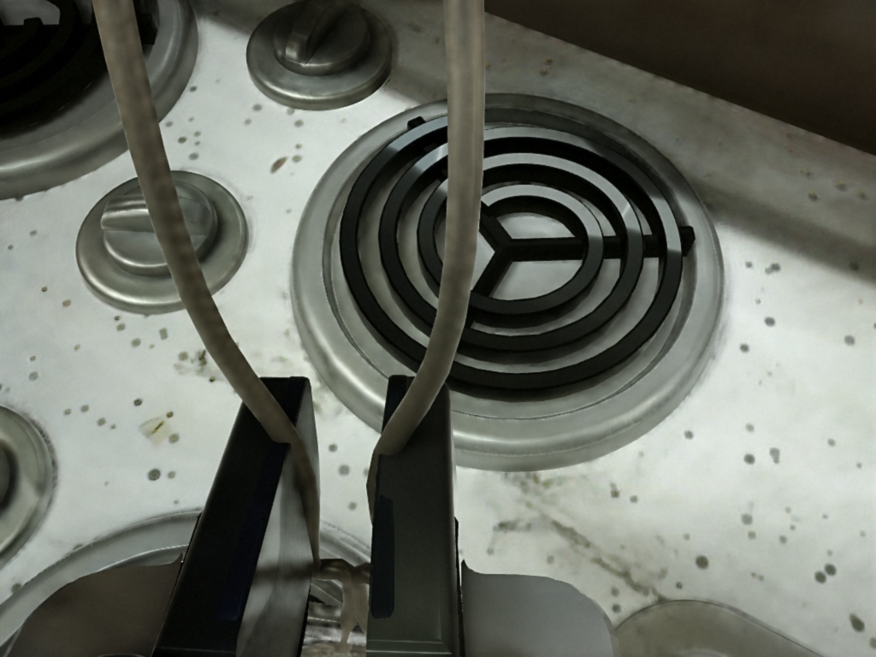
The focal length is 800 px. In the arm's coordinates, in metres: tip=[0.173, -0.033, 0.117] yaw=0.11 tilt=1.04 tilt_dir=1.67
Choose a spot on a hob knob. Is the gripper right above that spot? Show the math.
Hob knob: pixel (326, 27)
Where the gripper would land: (392, 608)
Offset right in the picture ≈ -0.029 m
Offset up in the picture ≈ 0.197 m
Picture right, in the arm's axes = (cos(yaw), sin(yaw)) = (cos(0.11), sin(0.11)) = (0.994, 0.110)
Picture up, in the arm's axes = (-sin(yaw), cos(yaw)) = (-0.110, 0.994)
Move = offset right · picture right + offset up · picture up = -0.029 · (0.994, 0.110) + 0.197 · (-0.110, 0.994) = (-0.050, 0.193) m
Goal = tip + move = (0.173, -0.033) + (-0.050, 0.193) = (0.123, 0.160) m
Length of the move = √((-0.050)² + 0.193²) = 0.199 m
Lined up (within 0.02 m)? 0.199 ≥ 0.02, so no
